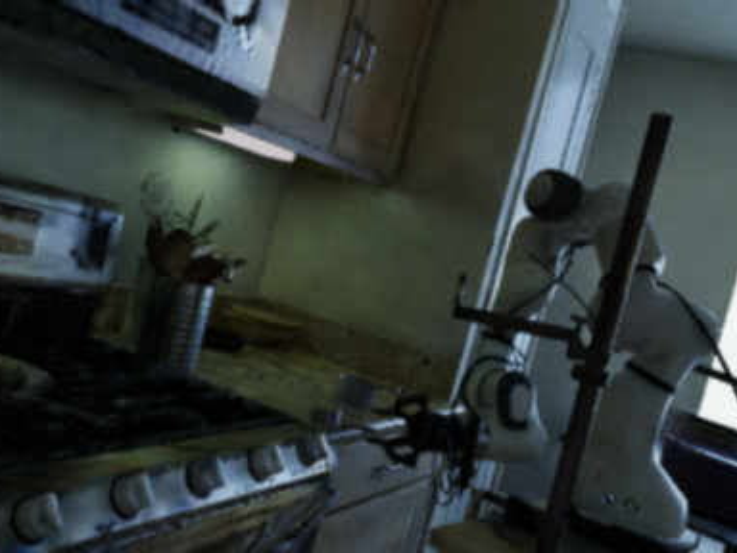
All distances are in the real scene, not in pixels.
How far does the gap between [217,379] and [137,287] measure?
0.971 ft

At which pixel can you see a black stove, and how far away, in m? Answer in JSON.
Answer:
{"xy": [133, 369], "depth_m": 1.528}

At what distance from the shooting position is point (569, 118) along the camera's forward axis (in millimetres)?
2508

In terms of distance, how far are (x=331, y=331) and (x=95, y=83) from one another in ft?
3.400

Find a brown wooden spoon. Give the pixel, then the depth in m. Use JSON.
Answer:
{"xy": [183, 248], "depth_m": 1.733}

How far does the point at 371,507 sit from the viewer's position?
187.4cm

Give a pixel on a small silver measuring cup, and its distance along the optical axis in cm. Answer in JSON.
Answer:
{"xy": [319, 411], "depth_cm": 161.0}

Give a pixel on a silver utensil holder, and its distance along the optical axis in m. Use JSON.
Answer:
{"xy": [202, 292], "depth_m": 1.685}

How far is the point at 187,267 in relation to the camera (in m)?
1.778

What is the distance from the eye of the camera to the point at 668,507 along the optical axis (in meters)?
1.450

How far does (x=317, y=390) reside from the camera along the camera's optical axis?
1905 millimetres

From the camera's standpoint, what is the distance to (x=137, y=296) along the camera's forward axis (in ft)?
6.185

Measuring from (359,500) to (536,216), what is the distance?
68.5 cm

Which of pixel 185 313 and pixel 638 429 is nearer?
pixel 638 429

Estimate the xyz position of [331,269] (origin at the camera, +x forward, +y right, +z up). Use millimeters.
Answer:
(2388, -100, 18)

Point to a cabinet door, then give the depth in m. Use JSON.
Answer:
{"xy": [404, 47], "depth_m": 2.189}

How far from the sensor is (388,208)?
7.626 ft

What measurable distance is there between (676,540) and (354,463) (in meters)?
0.598

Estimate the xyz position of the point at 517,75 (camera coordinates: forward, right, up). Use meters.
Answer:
(2.195, 0.364, 0.491)

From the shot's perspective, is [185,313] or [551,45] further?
[551,45]

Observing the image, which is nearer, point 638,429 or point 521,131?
point 638,429

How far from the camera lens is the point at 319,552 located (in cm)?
172.0
